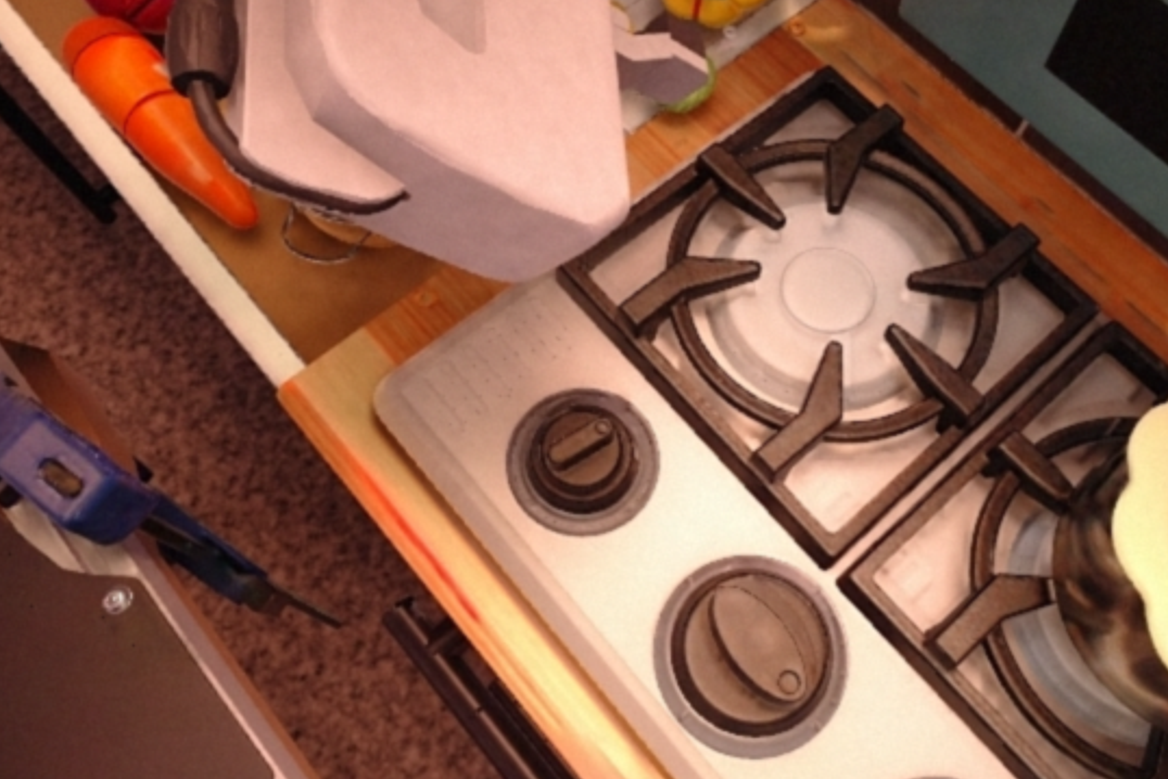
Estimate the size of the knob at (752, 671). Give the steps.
True size ~ 4.8 cm
Edge pixels: (752, 568), (752, 737)
Size in the image = 737 - 568 = 169 px
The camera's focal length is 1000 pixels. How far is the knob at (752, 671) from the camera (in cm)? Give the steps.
Distance = focal length * true size / size in the image = 1000 * 4.8 / 169 = 28.4 cm
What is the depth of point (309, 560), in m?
0.849
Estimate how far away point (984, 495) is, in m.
0.327
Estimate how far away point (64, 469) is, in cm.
27.0
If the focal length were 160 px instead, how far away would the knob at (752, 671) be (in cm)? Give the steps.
Distance = focal length * true size / size in the image = 160 * 4.8 / 169 = 4.5 cm
